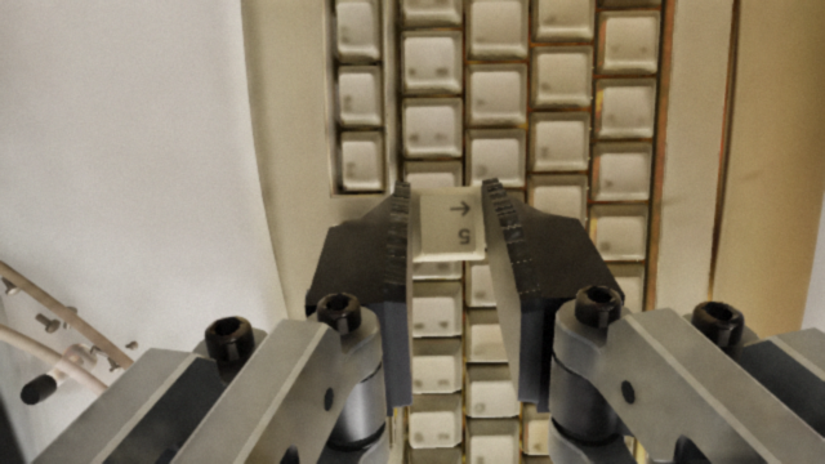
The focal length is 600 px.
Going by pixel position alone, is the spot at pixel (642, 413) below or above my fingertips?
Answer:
below
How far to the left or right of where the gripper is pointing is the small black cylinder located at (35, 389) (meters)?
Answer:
left by 0.124 meters
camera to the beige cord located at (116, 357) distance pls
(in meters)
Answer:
approximately 0.195 meters
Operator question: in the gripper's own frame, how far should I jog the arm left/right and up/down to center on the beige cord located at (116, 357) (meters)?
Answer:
left by 0.103 meters and down by 0.066 meters
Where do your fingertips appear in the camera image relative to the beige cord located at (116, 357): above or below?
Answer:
above
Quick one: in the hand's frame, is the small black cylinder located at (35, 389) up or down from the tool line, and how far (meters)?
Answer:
down by 0.070 meters
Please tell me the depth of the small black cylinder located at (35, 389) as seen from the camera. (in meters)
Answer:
approximately 0.186 meters
